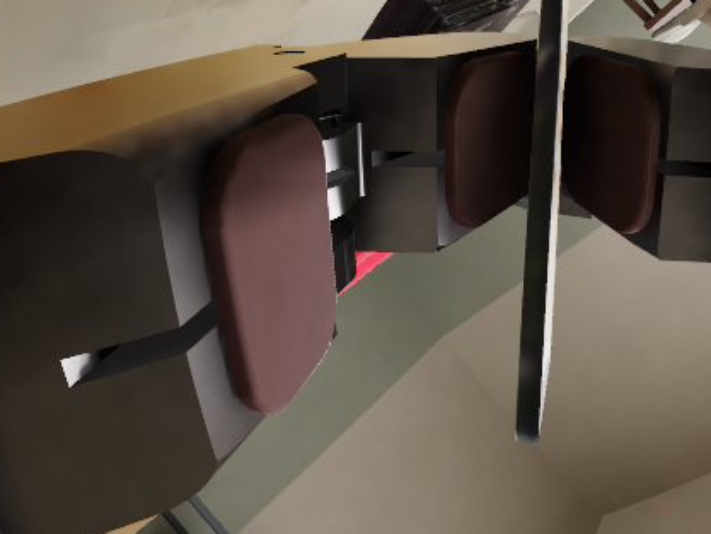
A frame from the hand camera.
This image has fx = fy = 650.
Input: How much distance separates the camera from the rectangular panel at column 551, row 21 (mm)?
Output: About 99 mm
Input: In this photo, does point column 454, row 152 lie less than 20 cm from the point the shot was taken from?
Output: Yes
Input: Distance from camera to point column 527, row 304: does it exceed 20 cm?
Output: No
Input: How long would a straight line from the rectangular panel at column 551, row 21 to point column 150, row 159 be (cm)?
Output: About 8 cm
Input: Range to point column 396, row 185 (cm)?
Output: About 10 cm
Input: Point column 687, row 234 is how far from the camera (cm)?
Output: About 9 cm
